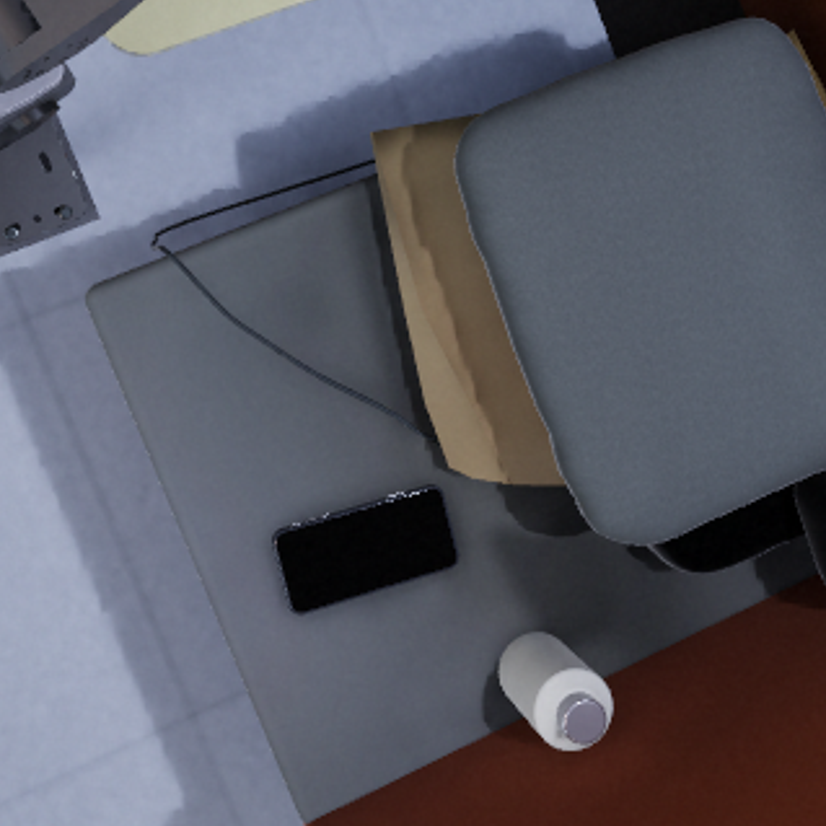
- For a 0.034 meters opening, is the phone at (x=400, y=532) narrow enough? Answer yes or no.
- No.
